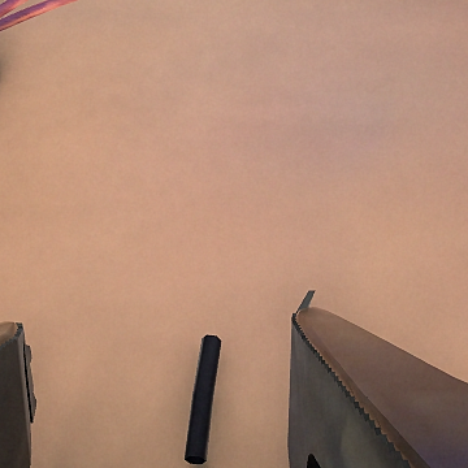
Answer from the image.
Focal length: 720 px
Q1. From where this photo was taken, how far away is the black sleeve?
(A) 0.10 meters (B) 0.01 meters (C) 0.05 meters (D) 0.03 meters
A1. A

